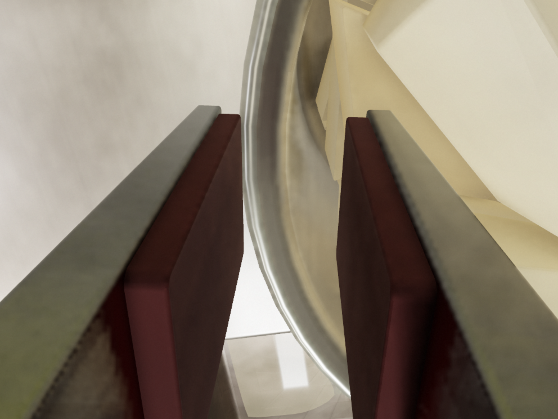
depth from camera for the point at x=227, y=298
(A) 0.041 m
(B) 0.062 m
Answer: B
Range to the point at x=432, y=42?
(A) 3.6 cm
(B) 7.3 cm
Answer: B
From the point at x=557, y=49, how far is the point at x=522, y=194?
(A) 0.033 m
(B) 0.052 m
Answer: A
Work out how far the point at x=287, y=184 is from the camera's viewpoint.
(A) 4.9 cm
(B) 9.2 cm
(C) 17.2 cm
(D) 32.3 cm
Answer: B
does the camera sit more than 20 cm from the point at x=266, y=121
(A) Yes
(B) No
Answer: B
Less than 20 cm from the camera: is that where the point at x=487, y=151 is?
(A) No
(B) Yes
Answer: B
